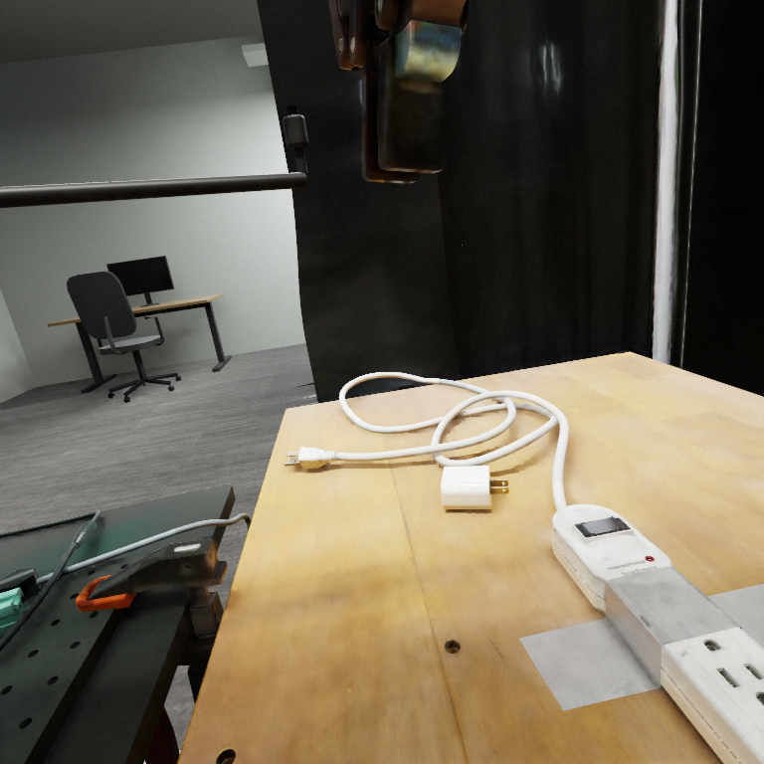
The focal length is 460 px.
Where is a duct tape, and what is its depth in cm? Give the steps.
Location: (570, 668)
Edges: (627, 575), (661, 663)
Span in the image = sqrt((661 - 627)**2 + (663 - 575)**2) = 94 px
Real span ~ 5.0 cm
Depth = focal length * real span / span in the image = 460 * 5.0 / 94 = 24.5 cm
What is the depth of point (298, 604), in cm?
32.8
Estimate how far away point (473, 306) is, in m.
0.775
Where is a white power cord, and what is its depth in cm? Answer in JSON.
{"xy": [555, 415], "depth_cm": 52.7}
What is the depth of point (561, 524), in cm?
32.8
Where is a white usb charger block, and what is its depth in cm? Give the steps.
Location: (469, 494)
Edges: (440, 487), (508, 487)
Span in the image = 508 - 440 = 68 px
Real span ~ 5.9 cm
Depth = focal length * real span / span in the image = 460 * 5.9 / 68 = 39.9 cm
